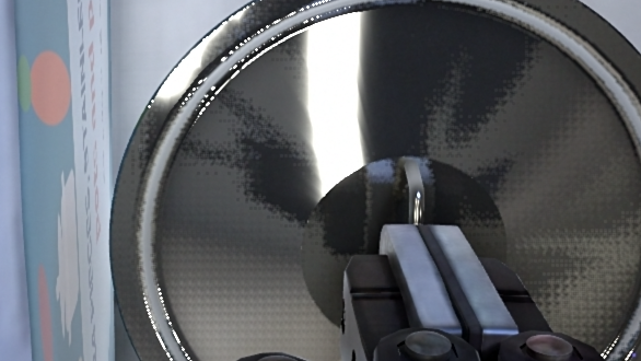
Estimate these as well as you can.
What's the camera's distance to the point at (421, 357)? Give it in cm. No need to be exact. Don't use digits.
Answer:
twelve centimetres
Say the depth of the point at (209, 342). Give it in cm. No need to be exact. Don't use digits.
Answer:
nineteen centimetres
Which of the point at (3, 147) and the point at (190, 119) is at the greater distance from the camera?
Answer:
the point at (190, 119)
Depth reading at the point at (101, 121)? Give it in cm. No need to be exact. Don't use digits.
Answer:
twenty-eight centimetres
